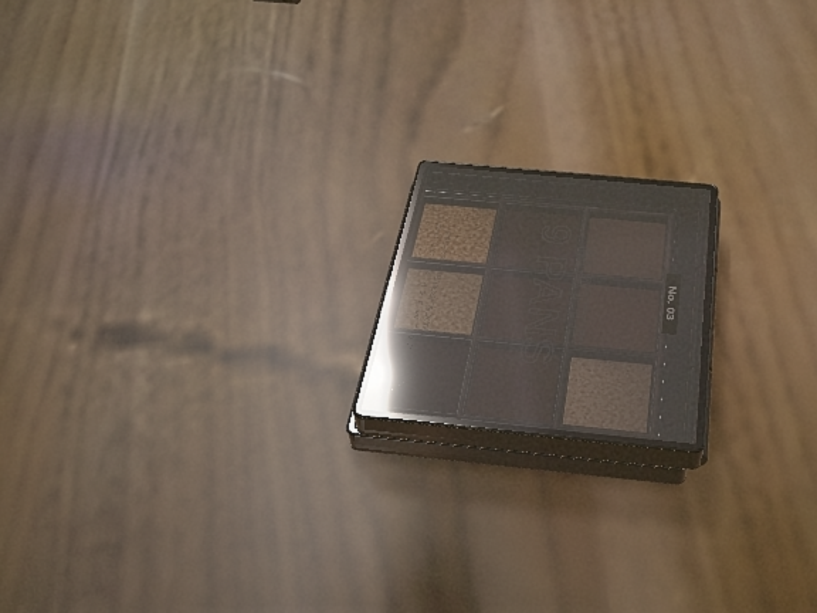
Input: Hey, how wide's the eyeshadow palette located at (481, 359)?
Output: I'd put it at 6.7 centimetres.
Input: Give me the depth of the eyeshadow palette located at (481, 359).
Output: 23.2 centimetres or so.
